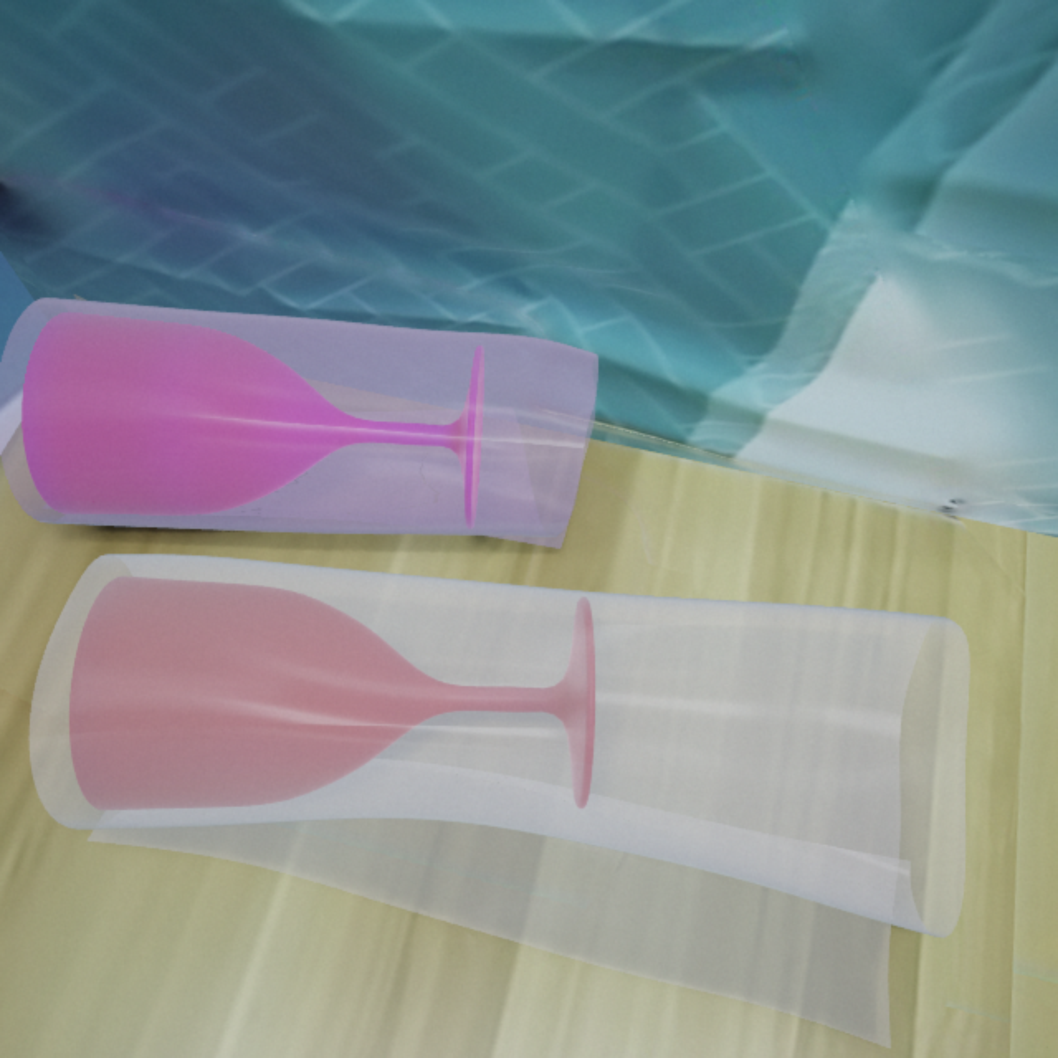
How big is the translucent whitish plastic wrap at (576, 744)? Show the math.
Physical span ≈ 30.9 cm
Endpoints: (63, 611), (965, 845)
Span in pixels = √((965 - 63)² + (845 - 611)²) = 932 px
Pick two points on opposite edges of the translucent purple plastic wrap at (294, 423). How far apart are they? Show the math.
Physical span ≈ 8.6 cm
Endpoints: (286, 532), (303, 317)
Span in pixels = √((303 - 286)² + (532 - 317)²) = 216 px
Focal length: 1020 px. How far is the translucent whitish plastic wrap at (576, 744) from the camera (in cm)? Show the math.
Distance from the camera = focal length · physical span / span in pixels = 1020 · 30.9 / 932 = 33.8 cm
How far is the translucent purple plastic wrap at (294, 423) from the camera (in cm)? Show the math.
Distance from the camera = focal length · physical span / span in pixels = 1020 · 8.6 / 216 = 40.6 cm
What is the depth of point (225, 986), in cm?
36.0
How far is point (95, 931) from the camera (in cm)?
36.8
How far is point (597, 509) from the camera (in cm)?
45.2
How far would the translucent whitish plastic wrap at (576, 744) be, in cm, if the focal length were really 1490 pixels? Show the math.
Distance from the camera = focal length · physical span / span in pixels = 1490 · 30.9 / 932 = 49.4 cm
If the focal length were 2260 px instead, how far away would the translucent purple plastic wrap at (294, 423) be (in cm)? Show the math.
Distance from the camera = focal length · physical span / span in pixels = 2260 · 8.6 / 216 = 90.0 cm
